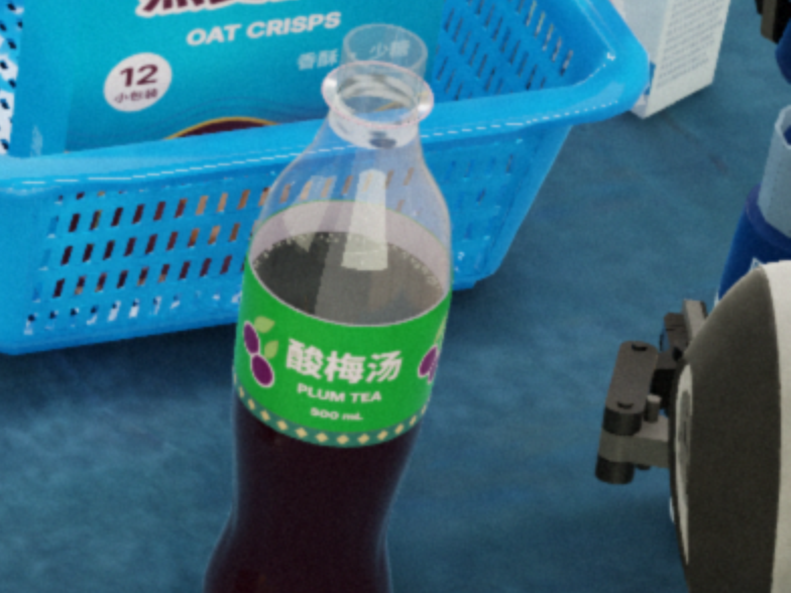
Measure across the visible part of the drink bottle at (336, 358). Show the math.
Actual size ≈ 6.1 cm
Edges: (236, 342), (433, 375)
Size in the image = √((433 - 236)² + (375 - 342)²) = 200 px
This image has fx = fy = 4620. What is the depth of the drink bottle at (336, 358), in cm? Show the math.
Depth = focal length × actual size / size in the image = 4620 × 6.1 / 200 = 140.9 cm
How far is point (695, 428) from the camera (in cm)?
120.9
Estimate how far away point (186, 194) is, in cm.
155.5
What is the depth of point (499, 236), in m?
1.627
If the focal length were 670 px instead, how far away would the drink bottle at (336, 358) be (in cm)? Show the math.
Depth = focal length × actual size / size in the image = 670 × 6.1 / 200 = 20.4 cm
